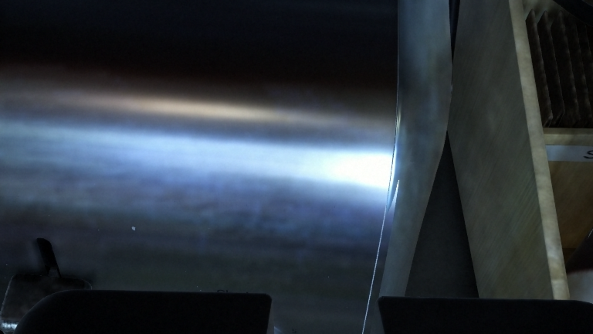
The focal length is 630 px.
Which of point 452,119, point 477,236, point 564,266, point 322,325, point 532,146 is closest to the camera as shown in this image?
point 322,325

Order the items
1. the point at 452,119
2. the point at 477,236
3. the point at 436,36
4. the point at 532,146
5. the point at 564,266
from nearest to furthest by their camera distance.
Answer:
the point at 436,36 → the point at 564,266 → the point at 532,146 → the point at 477,236 → the point at 452,119

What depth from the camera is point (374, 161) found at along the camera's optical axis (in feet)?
0.625

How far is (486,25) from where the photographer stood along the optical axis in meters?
0.358

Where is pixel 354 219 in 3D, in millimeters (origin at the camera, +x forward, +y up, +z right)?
(199, -16, 18)

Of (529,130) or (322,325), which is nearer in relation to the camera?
(322,325)

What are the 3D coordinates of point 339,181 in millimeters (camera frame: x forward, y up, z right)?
(193, -4, 13)

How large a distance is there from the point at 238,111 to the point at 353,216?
48 mm

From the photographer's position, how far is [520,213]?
30.4cm

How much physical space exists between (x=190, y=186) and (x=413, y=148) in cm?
7.0

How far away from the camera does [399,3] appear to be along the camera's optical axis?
0.676 feet

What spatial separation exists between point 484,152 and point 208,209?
0.209m

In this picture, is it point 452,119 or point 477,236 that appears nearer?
point 477,236

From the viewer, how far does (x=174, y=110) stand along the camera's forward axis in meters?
0.191

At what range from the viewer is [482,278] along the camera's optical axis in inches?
14.18

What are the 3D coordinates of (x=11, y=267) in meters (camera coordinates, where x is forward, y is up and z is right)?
(0.225, -0.036, -0.102)

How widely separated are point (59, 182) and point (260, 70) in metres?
0.073

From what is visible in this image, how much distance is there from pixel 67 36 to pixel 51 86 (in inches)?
0.69

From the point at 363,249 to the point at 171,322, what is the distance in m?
0.161

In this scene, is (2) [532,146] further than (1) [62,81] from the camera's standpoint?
Yes

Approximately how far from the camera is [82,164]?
196 mm

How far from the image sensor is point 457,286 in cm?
37.8

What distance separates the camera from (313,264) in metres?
0.211
